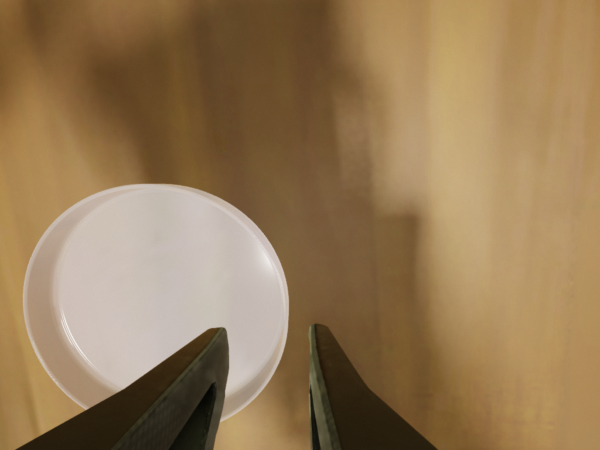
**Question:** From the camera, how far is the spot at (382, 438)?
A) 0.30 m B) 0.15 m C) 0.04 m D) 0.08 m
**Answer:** C) 0.04 m

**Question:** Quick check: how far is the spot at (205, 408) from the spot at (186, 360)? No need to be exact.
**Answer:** 0.02 m.

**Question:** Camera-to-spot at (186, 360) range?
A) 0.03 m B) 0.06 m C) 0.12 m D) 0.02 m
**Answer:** B) 0.06 m

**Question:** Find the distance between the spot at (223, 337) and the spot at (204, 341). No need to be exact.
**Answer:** 0.01 m.

